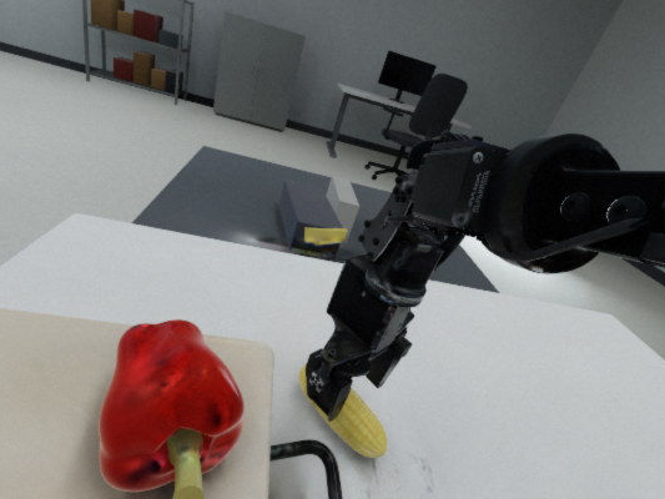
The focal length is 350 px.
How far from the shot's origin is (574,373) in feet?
1.522

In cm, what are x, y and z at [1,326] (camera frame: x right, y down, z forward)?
(-16.4, 3.8, 16.2)

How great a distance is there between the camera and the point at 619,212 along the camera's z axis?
0.326 feet

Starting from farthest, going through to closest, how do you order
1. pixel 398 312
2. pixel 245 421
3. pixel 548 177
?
1. pixel 398 312
2. pixel 245 421
3. pixel 548 177

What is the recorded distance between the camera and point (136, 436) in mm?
107

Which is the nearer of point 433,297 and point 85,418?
point 85,418

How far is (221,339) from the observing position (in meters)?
0.198

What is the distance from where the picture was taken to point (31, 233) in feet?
4.687

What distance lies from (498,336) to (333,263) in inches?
9.65

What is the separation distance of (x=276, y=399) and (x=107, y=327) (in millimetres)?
162

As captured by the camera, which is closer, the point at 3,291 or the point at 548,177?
the point at 548,177

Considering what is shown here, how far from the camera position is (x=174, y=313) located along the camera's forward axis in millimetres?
342

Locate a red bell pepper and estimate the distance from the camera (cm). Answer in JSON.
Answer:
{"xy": [151, 393], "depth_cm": 11.1}

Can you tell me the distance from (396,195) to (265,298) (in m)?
0.253

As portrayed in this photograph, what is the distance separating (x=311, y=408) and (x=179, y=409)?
20.5 cm

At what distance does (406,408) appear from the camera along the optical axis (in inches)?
13.05

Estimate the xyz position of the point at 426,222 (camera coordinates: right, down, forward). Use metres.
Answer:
(0.038, -0.011, 0.146)

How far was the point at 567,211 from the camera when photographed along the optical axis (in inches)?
4.43
